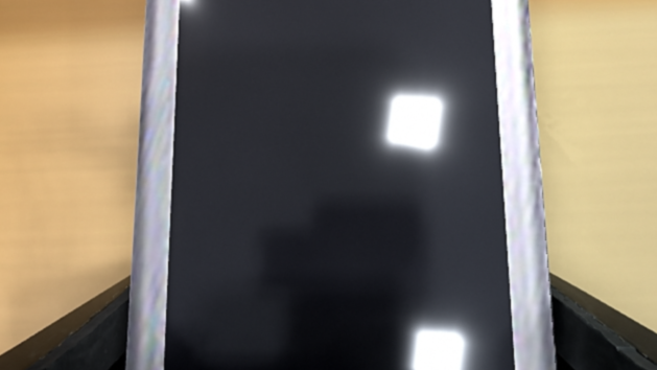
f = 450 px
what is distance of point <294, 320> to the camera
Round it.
Its depth is about 8 centimeters.
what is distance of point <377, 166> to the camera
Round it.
Its depth is about 8 centimeters.
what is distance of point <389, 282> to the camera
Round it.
Its depth is about 8 centimeters.
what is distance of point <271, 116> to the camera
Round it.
Its depth is about 9 centimeters.
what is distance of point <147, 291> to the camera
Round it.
Its depth is about 8 centimeters.
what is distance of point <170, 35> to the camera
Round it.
Its depth is about 9 centimeters.
